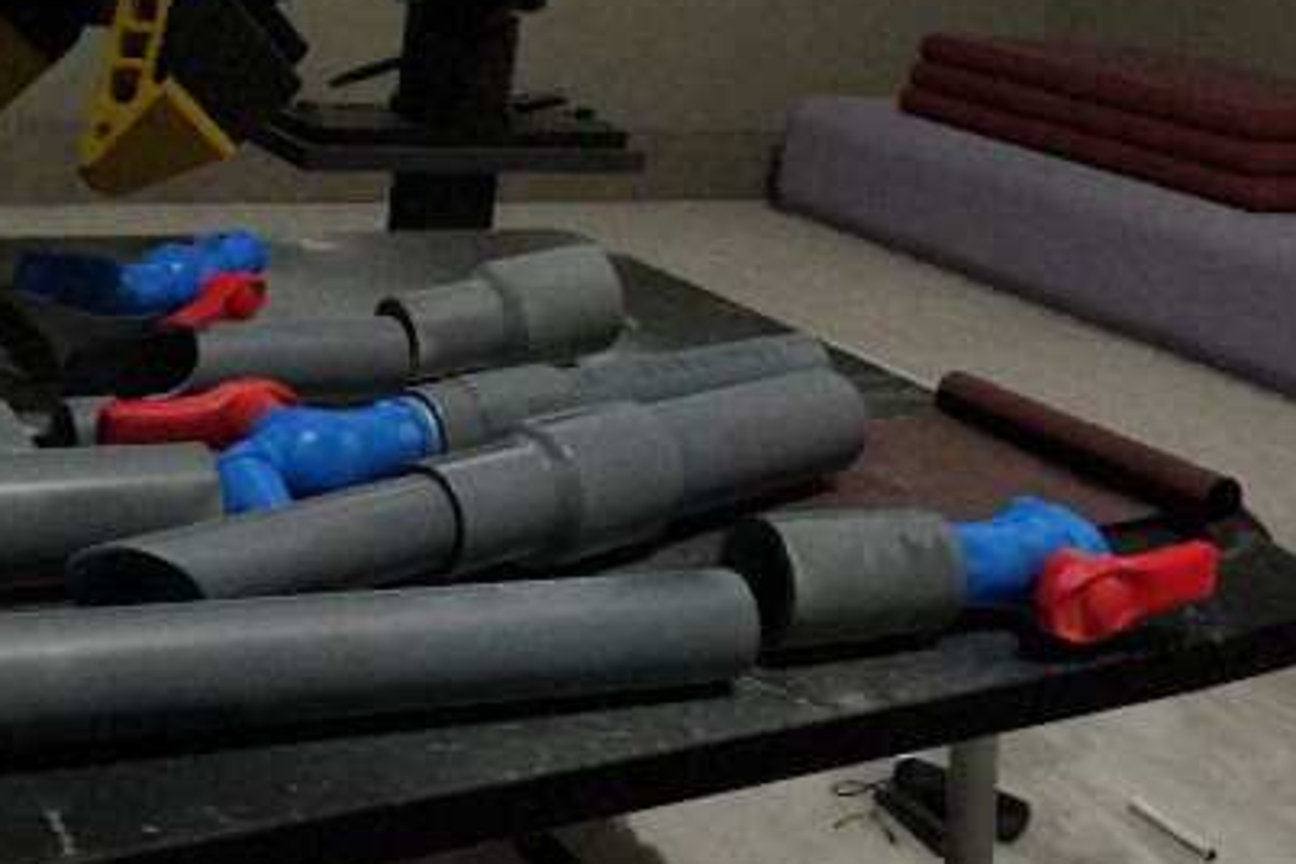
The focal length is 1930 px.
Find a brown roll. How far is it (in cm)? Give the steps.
Location: (1175, 485)
Endpoints: (938, 384), (1237, 513)
Size in pixels = sqrt((1237 - 938)**2 + (513 - 384)**2) = 326 px
Actual size ~ 11.4 cm
Depth = focal length * actual size / size in pixels = 1930 * 11.4 / 326 = 67.5 cm
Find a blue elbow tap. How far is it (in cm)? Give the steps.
Location: (153, 291)
Endpoints: (25, 295), (260, 274)
Size in pixels = sqrt((260 - 25)**2 + (295 - 274)**2) = 236 px
Actual size ~ 8.3 cm
Depth = focal length * actual size / size in pixels = 1930 * 8.3 / 236 = 67.9 cm
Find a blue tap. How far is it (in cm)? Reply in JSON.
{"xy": [1084, 588], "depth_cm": 50.1}
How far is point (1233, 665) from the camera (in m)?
0.544
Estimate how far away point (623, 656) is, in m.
0.440
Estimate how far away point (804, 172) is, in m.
2.475
